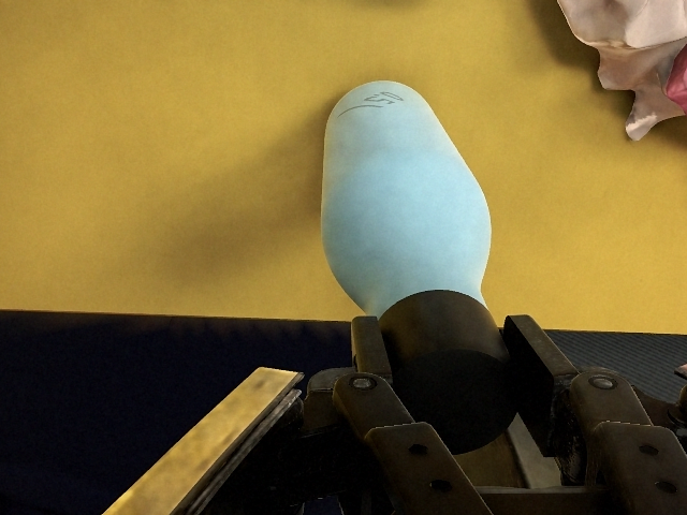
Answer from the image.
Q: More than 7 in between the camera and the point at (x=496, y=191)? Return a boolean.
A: True
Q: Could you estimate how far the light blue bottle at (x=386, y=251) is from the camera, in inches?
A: 7.7 in
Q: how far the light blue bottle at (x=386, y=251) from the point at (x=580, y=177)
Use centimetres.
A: 27.1 cm
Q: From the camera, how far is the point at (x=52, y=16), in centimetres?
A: 35.4 cm
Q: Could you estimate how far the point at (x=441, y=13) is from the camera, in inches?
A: 14.3 in
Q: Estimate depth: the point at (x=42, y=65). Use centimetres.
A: 36.7 cm
